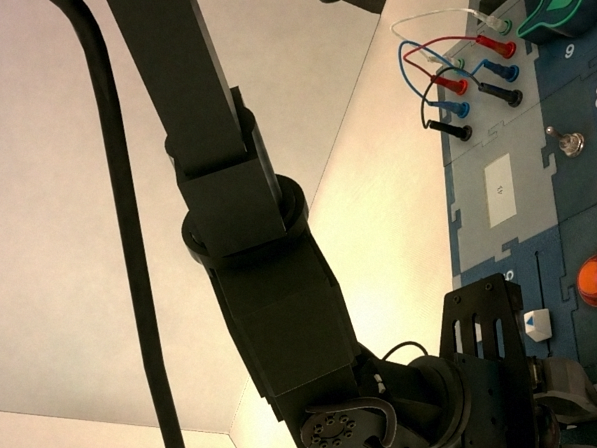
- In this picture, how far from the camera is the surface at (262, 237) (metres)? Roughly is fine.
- around 0.26 m
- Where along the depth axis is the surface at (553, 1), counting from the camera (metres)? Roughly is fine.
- around 0.55 m
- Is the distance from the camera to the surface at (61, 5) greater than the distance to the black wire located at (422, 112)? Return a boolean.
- false
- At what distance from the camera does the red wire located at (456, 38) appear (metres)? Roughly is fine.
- around 0.59 m
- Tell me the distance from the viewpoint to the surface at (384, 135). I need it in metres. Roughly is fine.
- around 0.94 m
